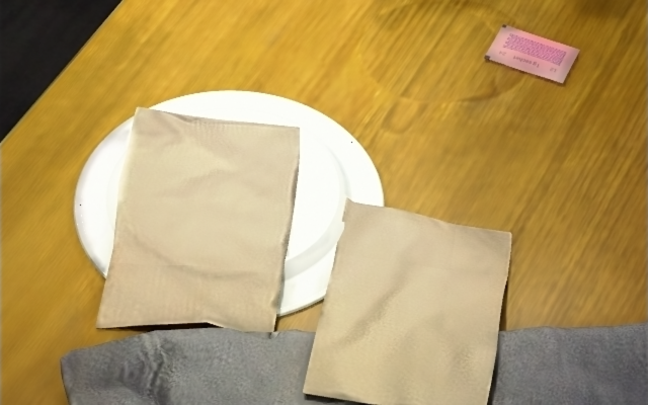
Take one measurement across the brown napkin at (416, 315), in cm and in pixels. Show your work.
True size ≈ 10.4 cm
Endpoints: (325, 296), (497, 332)
Size in the image = √((497 − 325)² + (332 − 296)²) = 176 px
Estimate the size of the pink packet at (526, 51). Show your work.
True size ≈ 5.4 cm
Endpoints: (494, 41), (570, 66)
Size in the image = √((570 − 494)² + (66 − 41)²) = 80 px
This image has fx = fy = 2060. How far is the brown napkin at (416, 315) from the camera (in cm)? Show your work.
Depth = focal length × true size ÷ size in the image = 2060 × 10.4 ÷ 176 = 121.7 cm
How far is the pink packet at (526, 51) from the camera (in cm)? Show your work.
Depth = focal length × true size ÷ size in the image = 2060 × 5.4 ÷ 80 = 139.1 cm
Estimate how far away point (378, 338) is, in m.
1.178
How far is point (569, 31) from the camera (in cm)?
137.7
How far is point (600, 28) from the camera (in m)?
1.380
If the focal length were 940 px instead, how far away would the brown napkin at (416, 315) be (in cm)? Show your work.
Depth = focal length × true size ÷ size in the image = 940 × 10.4 ÷ 176 = 55.5 cm
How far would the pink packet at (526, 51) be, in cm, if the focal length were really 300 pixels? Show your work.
Depth = focal length × true size ÷ size in the image = 300 × 5.4 ÷ 80 = 20.2 cm
